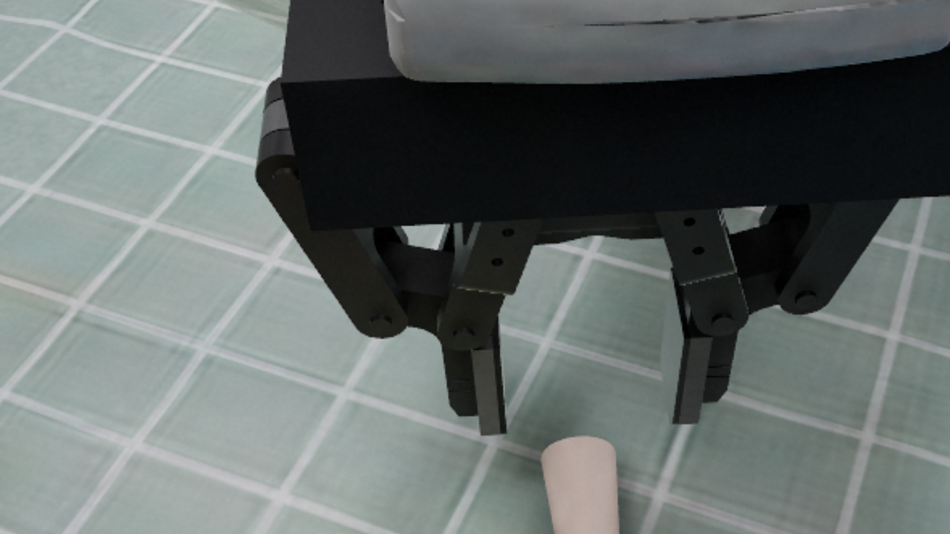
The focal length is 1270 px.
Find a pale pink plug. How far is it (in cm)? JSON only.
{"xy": [594, 513], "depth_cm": 31.3}
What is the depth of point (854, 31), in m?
0.134
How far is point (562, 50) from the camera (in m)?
0.134
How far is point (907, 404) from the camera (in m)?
0.355
